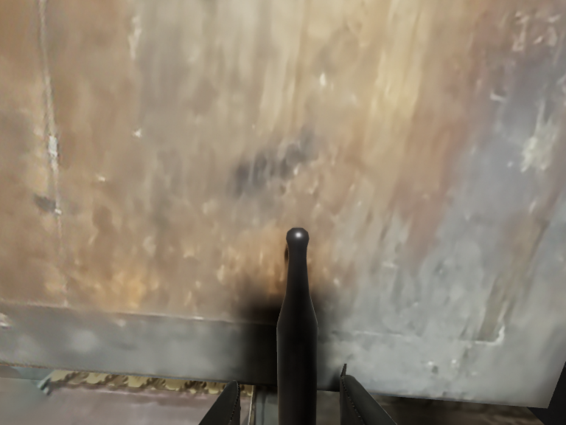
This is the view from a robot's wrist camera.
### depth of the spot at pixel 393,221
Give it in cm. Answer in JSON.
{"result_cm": 7.5}

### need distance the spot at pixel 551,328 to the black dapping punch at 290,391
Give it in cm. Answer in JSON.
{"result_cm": 9.2}

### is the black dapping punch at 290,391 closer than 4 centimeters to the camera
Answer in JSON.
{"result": false}

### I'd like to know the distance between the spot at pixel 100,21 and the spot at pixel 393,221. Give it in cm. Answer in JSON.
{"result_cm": 9.9}

